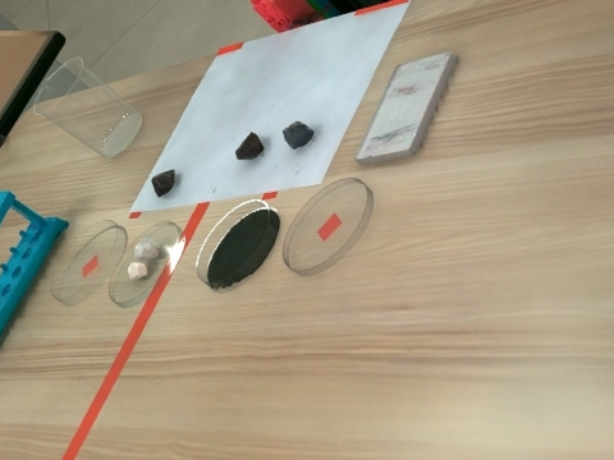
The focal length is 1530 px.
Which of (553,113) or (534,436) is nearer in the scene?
(534,436)

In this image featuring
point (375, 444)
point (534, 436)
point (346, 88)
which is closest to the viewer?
point (534, 436)

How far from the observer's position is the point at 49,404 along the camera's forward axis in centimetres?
139.7

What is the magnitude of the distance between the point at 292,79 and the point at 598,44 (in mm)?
391

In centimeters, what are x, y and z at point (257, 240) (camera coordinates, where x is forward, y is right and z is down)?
(130.1, -4.2, 0.9)

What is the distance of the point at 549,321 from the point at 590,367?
0.060m

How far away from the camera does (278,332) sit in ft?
3.932

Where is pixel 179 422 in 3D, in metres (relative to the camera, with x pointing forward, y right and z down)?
(1.222, -0.102, 0.154)

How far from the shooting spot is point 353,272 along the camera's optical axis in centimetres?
117.4

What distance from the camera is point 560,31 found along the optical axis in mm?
1173

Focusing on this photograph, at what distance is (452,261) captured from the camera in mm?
1094

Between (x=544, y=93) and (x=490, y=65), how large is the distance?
8.7 cm

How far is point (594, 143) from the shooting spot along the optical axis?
105.9cm

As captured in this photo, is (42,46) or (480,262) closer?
(480,262)

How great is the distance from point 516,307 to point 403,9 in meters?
0.442

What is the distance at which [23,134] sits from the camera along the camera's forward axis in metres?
1.866

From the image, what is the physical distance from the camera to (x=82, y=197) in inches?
64.03
